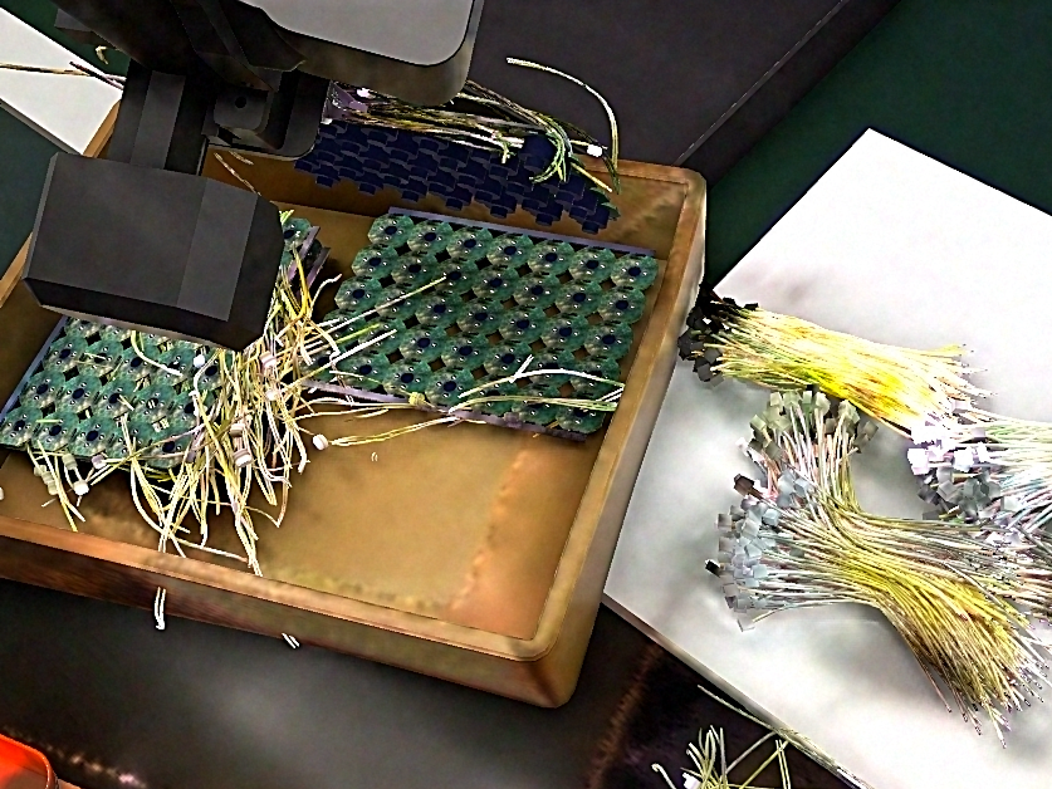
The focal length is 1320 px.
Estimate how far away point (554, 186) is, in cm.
44.1
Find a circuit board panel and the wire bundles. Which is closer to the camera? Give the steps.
Circuit board panel: pixel (82, 393), depth ~ 53.5 cm
Wire bundles: pixel (944, 581), depth ~ 44.7 cm
Depths: 44.7 < 53.5
Closer: wire bundles
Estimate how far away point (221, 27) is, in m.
0.305
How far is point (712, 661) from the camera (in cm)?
46.8
